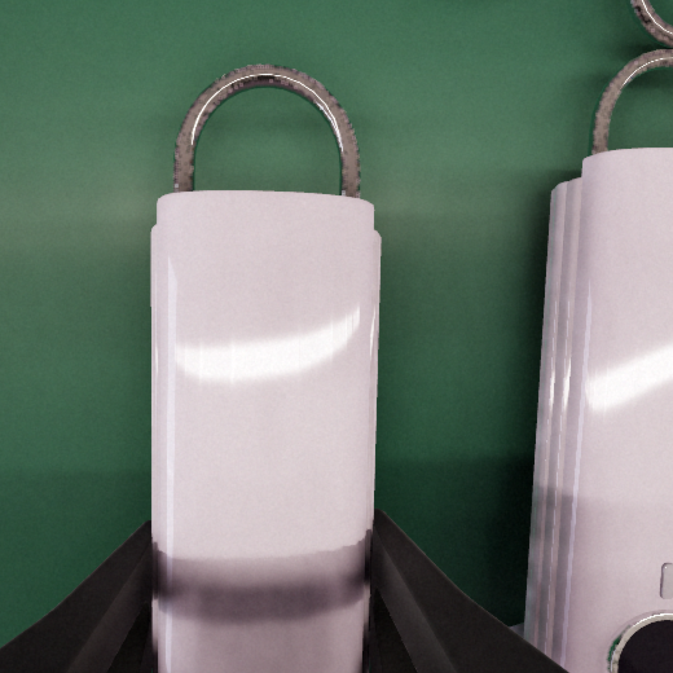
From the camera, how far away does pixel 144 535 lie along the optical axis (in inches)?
3.76

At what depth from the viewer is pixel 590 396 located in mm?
113

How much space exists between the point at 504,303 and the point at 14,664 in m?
0.118

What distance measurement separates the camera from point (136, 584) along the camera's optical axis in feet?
0.279

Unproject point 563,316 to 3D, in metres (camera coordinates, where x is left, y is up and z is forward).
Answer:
(-0.047, 0.004, 0.118)

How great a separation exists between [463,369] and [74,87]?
110 mm

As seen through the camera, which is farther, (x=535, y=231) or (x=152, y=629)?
(x=535, y=231)

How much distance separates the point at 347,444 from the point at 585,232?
0.066m

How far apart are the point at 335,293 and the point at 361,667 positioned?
65mm

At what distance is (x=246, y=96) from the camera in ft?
0.403

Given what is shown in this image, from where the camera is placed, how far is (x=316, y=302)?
3.39 inches

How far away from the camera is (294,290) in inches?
3.35

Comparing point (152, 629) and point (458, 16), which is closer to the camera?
point (152, 629)

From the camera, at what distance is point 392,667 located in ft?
0.298

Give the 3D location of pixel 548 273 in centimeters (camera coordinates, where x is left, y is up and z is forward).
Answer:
(-4.6, 1.4, 12.5)

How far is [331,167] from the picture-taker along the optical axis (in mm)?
127
